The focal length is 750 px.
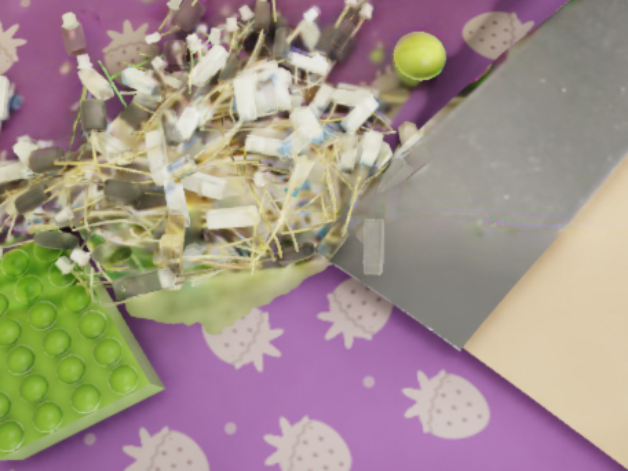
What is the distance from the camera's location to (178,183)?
373mm

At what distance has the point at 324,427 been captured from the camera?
0.412 m

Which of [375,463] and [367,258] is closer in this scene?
[367,258]

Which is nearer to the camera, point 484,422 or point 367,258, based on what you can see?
point 367,258

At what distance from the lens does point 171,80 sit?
43.8 centimetres

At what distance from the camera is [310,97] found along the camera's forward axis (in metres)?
0.464

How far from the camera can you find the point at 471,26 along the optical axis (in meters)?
0.472

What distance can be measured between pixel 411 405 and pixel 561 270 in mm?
113

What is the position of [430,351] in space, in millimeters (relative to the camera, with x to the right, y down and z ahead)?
(66, 66, 419)

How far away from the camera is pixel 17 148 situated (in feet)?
1.494

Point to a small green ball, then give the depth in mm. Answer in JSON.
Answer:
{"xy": [416, 48], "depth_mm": 435}

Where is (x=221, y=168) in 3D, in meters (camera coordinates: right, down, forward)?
(-0.053, -0.038, 0.429)

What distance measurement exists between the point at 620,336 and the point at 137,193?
10.71 inches

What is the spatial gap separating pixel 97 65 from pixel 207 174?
11.9 cm

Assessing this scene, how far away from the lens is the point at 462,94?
43.2cm

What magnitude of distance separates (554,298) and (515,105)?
0.114 meters

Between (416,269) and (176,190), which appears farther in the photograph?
(416,269)

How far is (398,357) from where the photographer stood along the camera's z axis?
41.9cm
